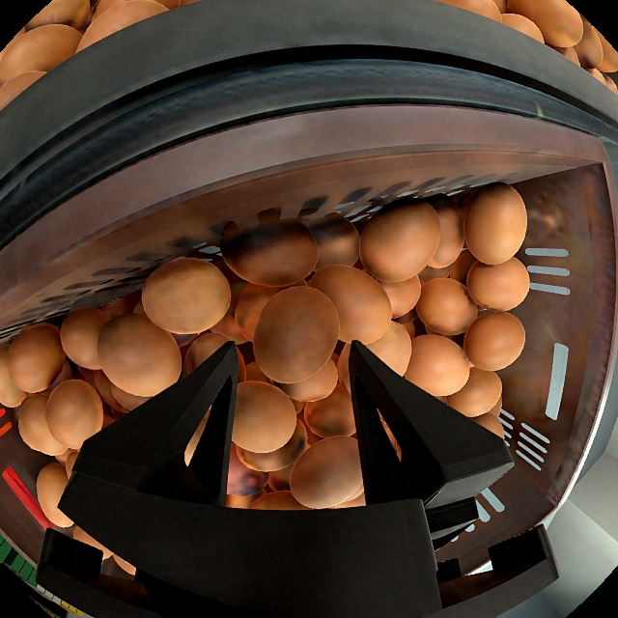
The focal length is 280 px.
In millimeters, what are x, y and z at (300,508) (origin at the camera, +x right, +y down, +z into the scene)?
(-5, 127, 144)

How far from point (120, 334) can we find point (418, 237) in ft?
0.503

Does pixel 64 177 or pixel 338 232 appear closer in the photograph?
pixel 64 177

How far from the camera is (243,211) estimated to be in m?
0.085

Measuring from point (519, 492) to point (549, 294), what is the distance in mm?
197

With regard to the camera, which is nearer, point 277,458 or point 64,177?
point 64,177

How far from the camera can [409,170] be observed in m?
0.079

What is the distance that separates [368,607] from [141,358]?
0.409 ft

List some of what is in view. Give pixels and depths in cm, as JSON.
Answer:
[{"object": "brown egg", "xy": [293, 341], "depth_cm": 10.7}]

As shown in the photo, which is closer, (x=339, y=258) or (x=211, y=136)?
(x=211, y=136)

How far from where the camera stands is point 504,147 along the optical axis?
61 mm

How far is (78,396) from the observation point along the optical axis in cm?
10.8

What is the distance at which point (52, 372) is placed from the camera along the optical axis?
0.113m

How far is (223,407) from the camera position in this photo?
0.098 m

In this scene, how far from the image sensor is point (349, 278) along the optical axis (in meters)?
0.139

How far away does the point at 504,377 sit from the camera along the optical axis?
212mm

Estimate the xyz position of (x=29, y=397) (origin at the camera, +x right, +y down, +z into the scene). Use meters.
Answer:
(-0.186, 0.059, 0.109)
